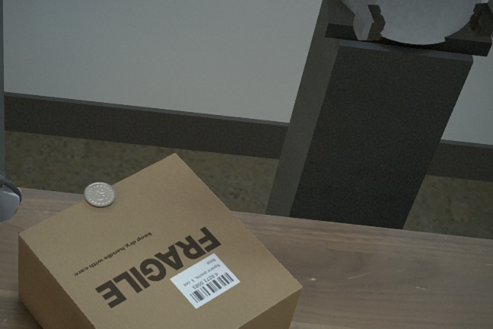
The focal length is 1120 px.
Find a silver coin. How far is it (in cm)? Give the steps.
Location: (93, 197)
Opposite edges: (83, 194), (115, 194)
Span in pixels = 115 - 83 = 32 px
Physical span ≈ 2.4 cm
Distance = focal length · physical span / span in pixels = 1120 · 2.4 / 32 = 84.0 cm
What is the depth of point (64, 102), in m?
2.077
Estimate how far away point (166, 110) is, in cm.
209.9
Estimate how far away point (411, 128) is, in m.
1.223
